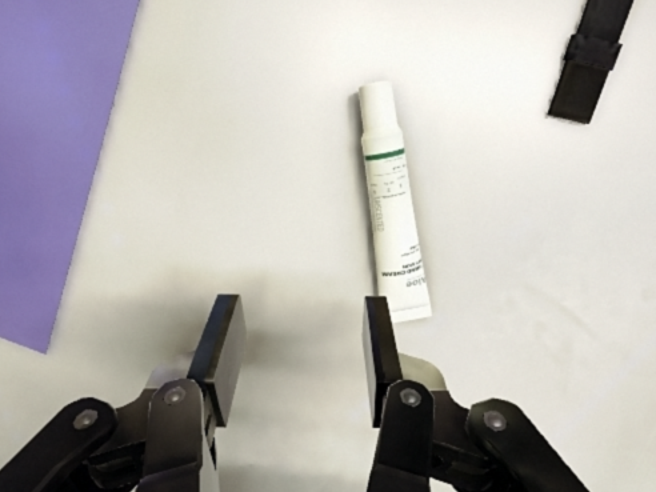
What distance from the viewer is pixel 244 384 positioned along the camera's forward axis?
0.881 ft

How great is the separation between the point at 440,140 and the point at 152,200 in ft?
0.582

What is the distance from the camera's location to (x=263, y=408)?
10.76 inches

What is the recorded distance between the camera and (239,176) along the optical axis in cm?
23.2

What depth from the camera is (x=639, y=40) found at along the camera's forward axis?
0.212 m

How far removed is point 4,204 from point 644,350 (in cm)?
42.8

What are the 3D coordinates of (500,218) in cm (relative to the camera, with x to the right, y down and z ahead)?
(10.7, -1.7, 23.6)

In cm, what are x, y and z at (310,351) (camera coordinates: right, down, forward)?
(-1.3, 7.4, 26.1)

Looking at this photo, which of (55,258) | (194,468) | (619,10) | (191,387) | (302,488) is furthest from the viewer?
(302,488)

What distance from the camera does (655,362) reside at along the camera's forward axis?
259 millimetres

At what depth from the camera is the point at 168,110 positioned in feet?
0.734

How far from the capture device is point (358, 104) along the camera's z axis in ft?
0.727

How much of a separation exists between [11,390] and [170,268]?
15.9 cm

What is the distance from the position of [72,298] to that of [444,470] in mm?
259

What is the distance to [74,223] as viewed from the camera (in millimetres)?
238

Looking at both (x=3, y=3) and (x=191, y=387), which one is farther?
(x=3, y=3)

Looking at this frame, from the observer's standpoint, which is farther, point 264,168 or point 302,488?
point 302,488

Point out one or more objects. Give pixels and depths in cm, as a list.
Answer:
- white tube [396,223]: 21.6 cm
